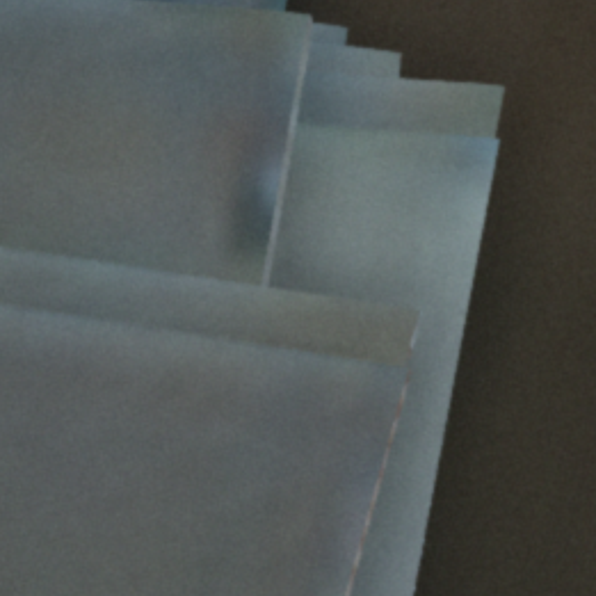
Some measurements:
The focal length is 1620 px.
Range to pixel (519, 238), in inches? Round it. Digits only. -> 8
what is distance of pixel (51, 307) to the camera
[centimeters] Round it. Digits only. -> 14
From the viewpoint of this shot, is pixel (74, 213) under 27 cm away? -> Yes.
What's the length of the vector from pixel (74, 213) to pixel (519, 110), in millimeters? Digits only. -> 81
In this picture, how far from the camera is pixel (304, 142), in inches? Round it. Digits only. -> 6
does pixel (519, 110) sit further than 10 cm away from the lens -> Yes.
